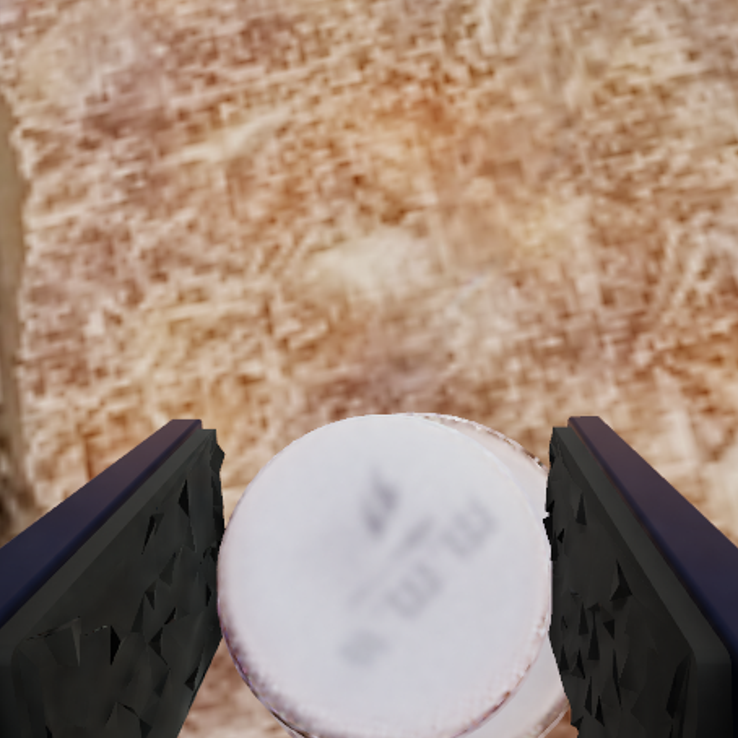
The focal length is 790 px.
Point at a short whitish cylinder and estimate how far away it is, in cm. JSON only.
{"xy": [340, 616], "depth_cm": 9.1}
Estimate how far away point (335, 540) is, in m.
0.092
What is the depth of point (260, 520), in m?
0.093
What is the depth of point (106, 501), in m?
0.068
